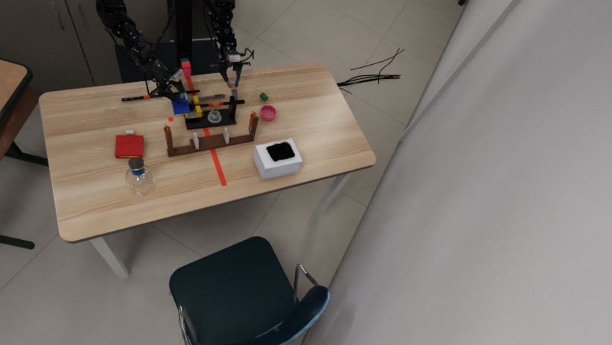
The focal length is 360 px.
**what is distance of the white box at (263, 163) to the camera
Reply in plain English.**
From where the picture was taken, the white box at (263, 163) is about 134 cm away.

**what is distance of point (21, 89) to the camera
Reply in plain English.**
From where the picture was taken, point (21, 89) is about 131 cm away.

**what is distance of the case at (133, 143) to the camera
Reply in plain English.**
From where the picture was taken, the case at (133, 143) is about 131 cm away.

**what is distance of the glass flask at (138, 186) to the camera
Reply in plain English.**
From where the picture was taken, the glass flask at (138, 186) is about 118 cm away.

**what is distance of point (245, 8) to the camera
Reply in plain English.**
From where the picture was taken, point (245, 8) is about 293 cm away.

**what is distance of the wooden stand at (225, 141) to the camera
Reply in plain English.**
From where the picture was taken, the wooden stand at (225, 141) is about 143 cm away.

